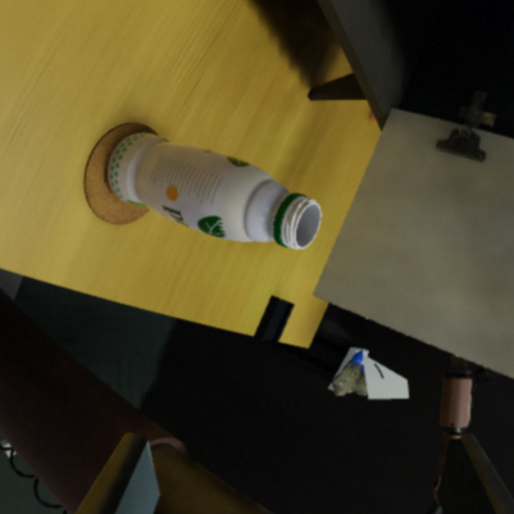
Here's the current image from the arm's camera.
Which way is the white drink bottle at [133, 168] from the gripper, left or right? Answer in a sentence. Pretty sure it's left.
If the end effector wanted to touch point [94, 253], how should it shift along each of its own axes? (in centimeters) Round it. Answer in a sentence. It's 20 cm left, 2 cm down and 31 cm forward in the gripper's frame.
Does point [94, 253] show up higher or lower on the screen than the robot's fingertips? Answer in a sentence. In the image, point [94, 253] appears higher than the robot's fingertips.
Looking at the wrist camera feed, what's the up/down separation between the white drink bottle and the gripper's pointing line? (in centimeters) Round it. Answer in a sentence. The white drink bottle is 6 cm up.
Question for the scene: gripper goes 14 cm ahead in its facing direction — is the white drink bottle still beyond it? Yes.
